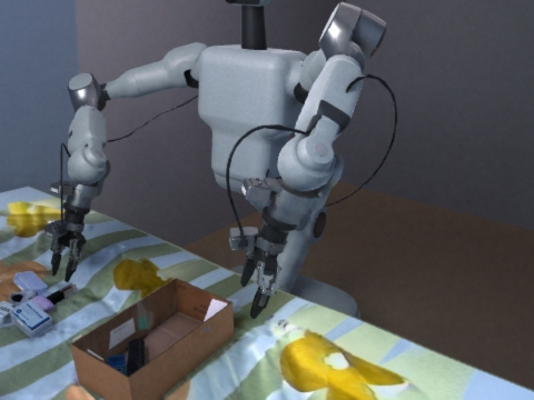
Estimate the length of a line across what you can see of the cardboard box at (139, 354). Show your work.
Real size ≈ 36.1 cm
Opposite edges: (85, 387), (229, 301)
Size in the image = √((229 − 85)² + (387 − 301)²) = 168 px
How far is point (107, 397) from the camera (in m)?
1.111
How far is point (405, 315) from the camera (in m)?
2.491
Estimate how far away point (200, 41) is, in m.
2.746
